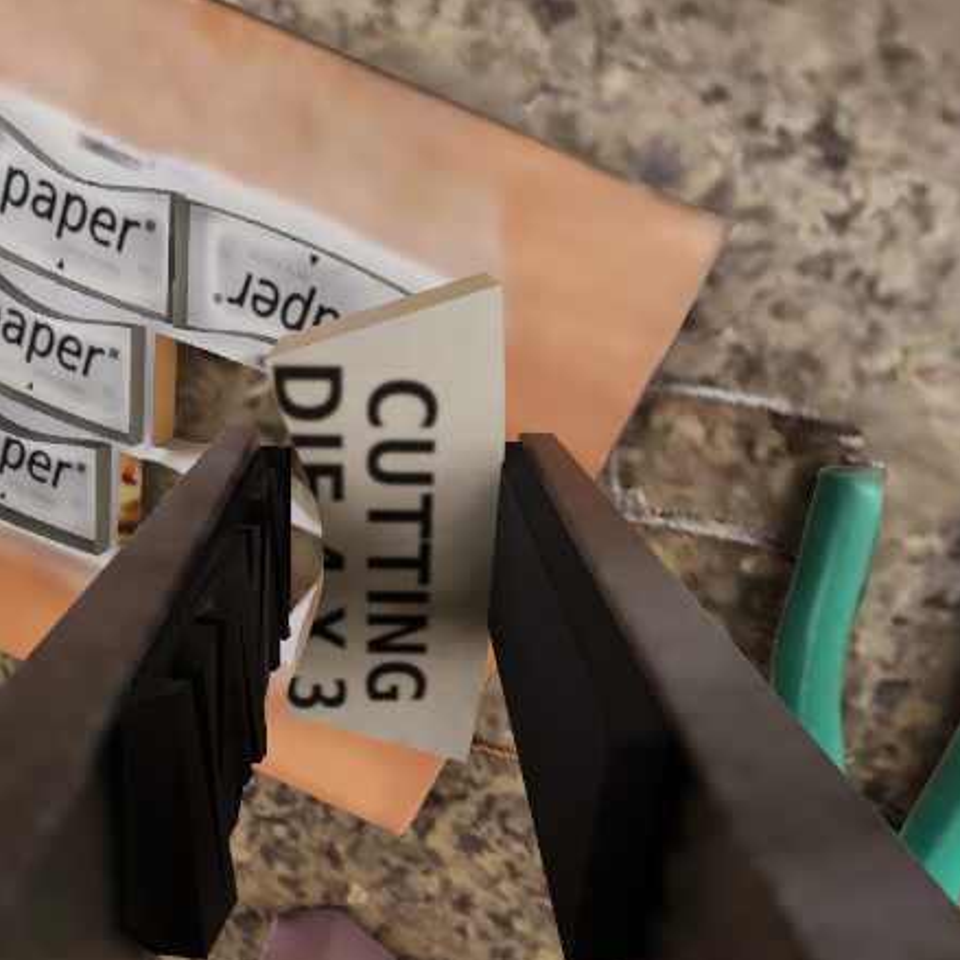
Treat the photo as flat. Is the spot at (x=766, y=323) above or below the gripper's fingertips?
above
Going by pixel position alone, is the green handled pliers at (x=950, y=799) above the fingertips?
no
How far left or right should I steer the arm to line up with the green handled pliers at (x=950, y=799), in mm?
123 to the right
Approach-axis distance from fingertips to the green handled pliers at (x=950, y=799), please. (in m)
0.048
